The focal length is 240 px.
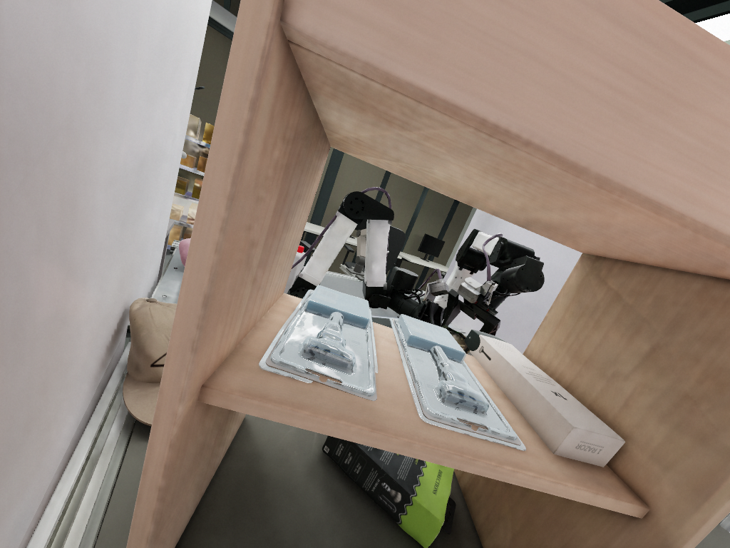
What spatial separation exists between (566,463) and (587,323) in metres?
0.17

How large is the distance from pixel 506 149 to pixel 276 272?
21.7 cm

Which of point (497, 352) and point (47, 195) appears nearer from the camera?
point (47, 195)

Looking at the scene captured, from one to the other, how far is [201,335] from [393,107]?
166 mm

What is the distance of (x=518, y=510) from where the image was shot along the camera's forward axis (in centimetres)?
30.2

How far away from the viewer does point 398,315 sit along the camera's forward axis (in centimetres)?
107.5

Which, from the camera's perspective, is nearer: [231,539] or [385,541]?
[231,539]

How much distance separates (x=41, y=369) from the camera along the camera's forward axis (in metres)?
0.19

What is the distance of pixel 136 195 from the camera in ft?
1.08

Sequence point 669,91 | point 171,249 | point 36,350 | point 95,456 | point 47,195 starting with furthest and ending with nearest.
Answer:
point 171,249
point 95,456
point 36,350
point 47,195
point 669,91

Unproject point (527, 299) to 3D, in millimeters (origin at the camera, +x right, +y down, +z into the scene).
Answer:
(690, 108, 1015)

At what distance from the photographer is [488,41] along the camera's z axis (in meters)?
0.10

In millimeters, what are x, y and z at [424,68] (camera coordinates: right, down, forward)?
(26, -91, 106)

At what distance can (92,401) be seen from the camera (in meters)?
0.34

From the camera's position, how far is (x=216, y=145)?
0.10m

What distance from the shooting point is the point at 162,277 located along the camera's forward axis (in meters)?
0.66

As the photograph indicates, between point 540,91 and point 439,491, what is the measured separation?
0.44m

